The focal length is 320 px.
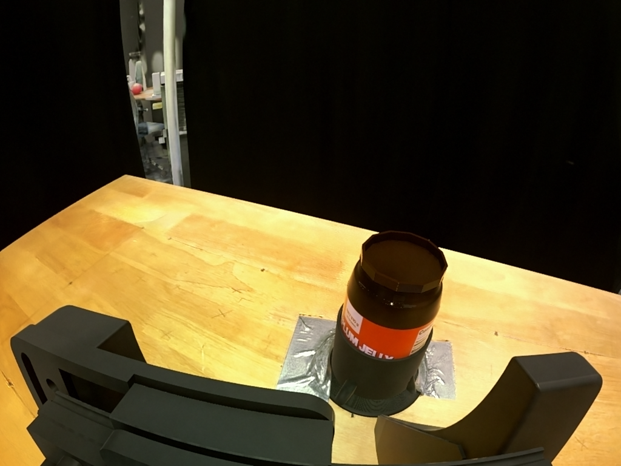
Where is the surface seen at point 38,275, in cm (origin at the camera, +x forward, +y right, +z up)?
(34.9, -39.6, -6.2)

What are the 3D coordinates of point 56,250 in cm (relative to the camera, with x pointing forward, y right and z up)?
(40.1, -40.4, -2.7)

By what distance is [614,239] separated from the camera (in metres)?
0.51

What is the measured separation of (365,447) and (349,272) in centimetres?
22.2

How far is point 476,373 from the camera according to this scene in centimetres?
27.1

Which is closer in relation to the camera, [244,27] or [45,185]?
[45,185]

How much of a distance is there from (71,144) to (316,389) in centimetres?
66.5

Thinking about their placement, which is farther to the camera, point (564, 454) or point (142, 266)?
point (142, 266)

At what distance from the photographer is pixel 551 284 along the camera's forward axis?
0.38 metres

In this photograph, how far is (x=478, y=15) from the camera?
0.47 metres

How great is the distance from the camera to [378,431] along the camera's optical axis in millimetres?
132

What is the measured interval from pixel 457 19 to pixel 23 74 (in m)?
0.85

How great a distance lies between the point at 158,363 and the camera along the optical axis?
27.0 centimetres

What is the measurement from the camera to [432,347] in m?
0.30

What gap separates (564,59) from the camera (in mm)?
419

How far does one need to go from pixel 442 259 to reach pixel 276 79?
0.61 metres

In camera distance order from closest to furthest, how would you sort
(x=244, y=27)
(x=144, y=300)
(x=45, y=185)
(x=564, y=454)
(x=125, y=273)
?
(x=564, y=454), (x=144, y=300), (x=125, y=273), (x=45, y=185), (x=244, y=27)
